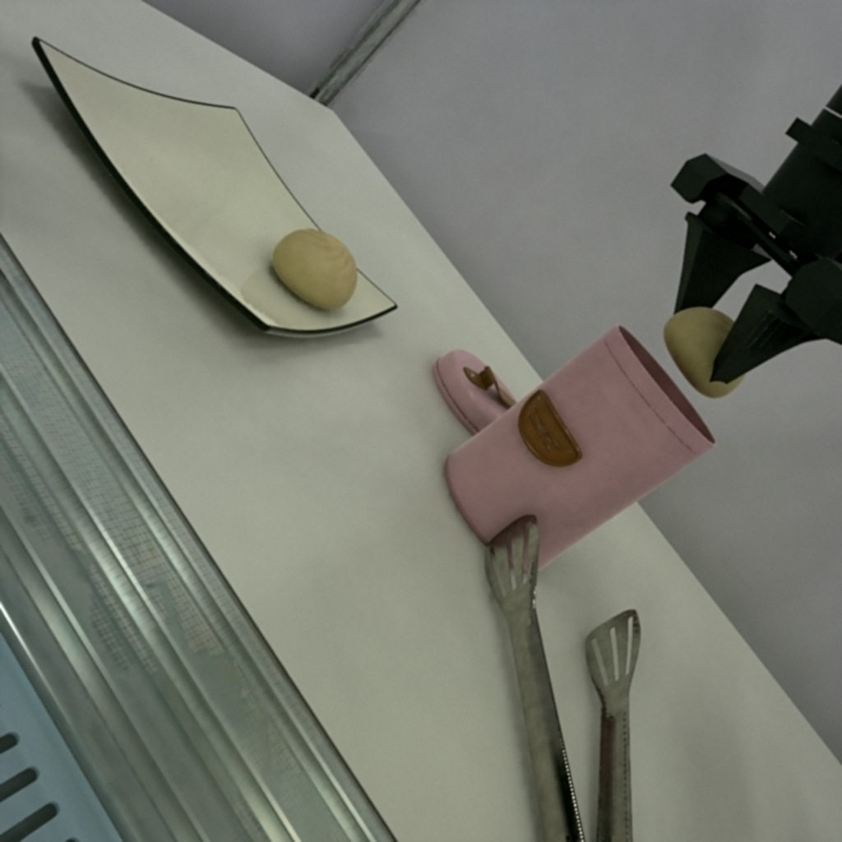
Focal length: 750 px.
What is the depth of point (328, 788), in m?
0.283
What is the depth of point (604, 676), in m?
0.524
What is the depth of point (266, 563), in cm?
32.9
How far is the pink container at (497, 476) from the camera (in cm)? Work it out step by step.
Actual size ≈ 10.0 cm
Opposite edges: (526, 395), (618, 514)
Size in pixels = √((618 − 526)² + (514 − 395)²) = 150 px
Depth = focal length × actual size ÷ size in pixels = 750 × 10.0 ÷ 150 = 50.0 cm
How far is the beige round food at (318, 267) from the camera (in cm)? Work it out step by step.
Actual size ≈ 6.0 cm
Opposite edges: (279, 241), (354, 291)
Size in pixels = √((354 − 279)² + (291 − 241)²) = 90 px
Depth = focal length × actual size ÷ size in pixels = 750 × 6.0 ÷ 90 = 50.0 cm
